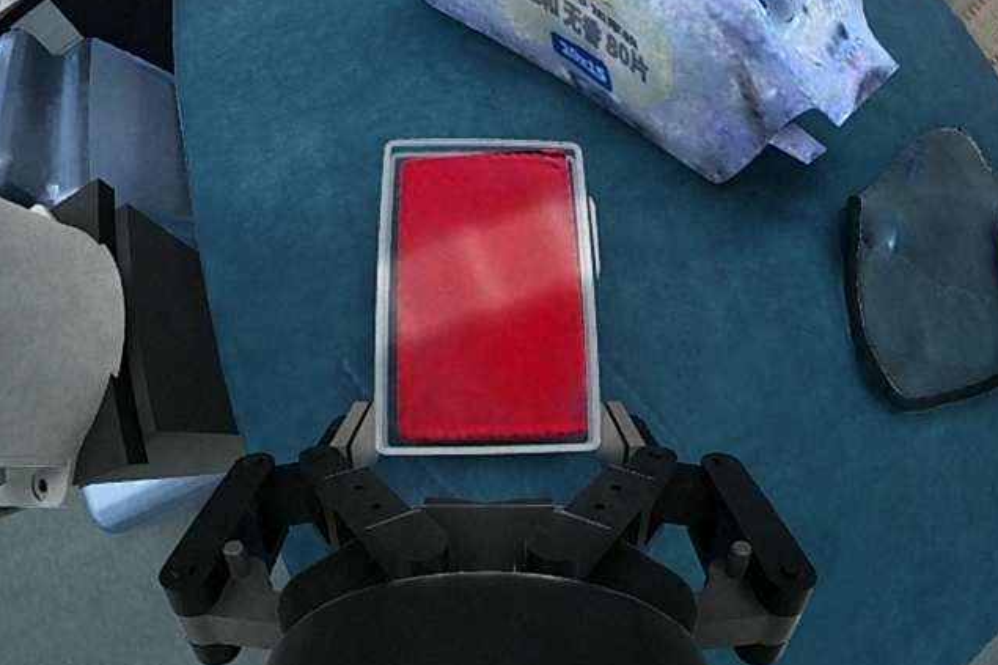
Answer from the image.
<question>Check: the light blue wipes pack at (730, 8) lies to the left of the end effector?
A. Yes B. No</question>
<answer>B</answer>
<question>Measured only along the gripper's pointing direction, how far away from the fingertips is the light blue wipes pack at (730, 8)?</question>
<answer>0.9 centimeters</answer>
